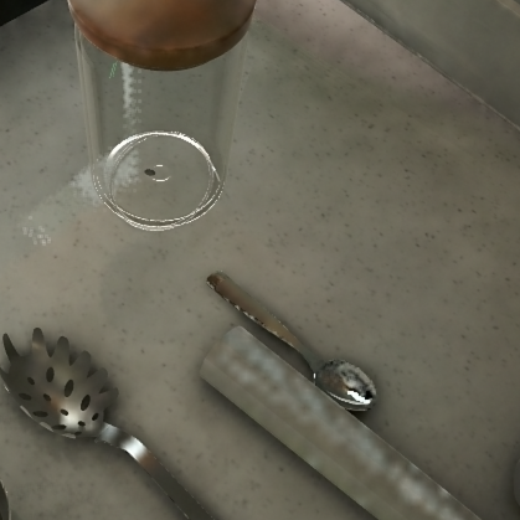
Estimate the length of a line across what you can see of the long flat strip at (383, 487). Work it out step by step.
Actual size ≈ 4.3 cm
Opposite edges: (367, 509), (407, 459)
Apparent size = √((407 − 367)² + (509 − 459)²) = 64 px
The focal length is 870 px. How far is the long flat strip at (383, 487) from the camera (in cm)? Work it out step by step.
Distance from the camera = focal length × actual size ÷ apparent size = 870 × 4.3 ÷ 64 = 58.5 cm
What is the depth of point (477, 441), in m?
0.63
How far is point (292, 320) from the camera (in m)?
0.66
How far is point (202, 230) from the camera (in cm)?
69.0
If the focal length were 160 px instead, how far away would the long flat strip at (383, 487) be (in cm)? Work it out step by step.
Distance from the camera = focal length × actual size ÷ apparent size = 160 × 4.3 ÷ 64 = 10.8 cm
